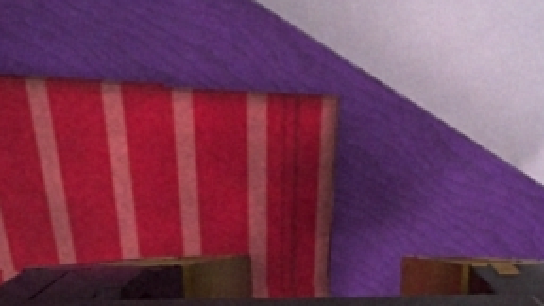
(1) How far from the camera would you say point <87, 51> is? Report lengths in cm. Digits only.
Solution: 14.5
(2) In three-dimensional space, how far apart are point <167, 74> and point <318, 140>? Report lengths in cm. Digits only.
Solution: 5.8
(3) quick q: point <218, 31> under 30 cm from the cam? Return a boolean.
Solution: True
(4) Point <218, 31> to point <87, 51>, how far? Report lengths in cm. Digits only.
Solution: 4.6
